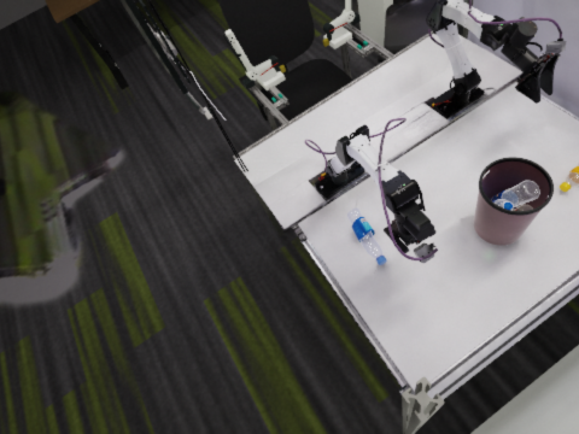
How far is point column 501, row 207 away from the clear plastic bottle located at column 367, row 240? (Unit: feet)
1.5 ft
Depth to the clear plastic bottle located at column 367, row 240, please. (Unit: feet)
4.5 ft
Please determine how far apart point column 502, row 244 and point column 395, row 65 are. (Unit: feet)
3.2 ft
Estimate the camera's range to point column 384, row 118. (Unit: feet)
5.5 ft
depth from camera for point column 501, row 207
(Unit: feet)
3.6 ft
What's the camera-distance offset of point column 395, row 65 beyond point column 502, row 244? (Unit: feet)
1.8 ft
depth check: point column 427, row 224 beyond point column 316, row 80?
no
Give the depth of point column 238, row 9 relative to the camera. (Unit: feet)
6.6 ft
